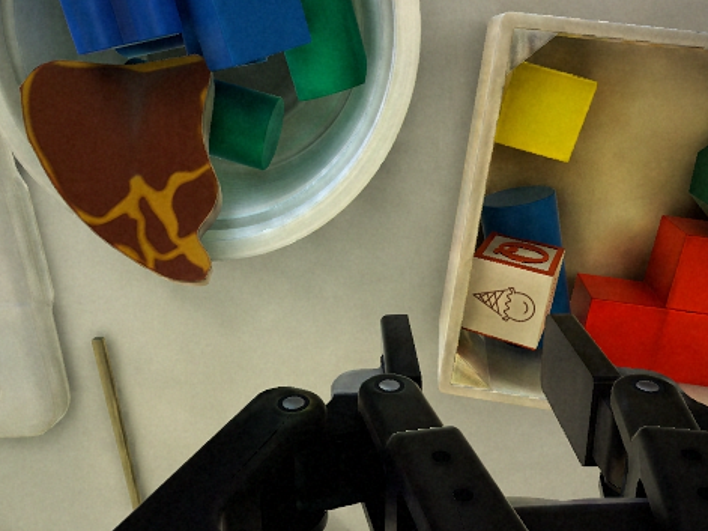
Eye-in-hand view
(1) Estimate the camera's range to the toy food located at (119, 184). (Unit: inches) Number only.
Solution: 8.6
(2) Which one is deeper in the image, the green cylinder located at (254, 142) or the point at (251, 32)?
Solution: green cylinder located at (254, 142)
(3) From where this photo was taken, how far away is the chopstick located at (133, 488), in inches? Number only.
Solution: 13.6
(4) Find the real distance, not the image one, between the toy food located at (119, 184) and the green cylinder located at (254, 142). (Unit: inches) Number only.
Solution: 2.0
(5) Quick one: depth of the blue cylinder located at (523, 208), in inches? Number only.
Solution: 9.5
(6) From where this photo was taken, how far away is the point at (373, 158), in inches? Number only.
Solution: 8.4
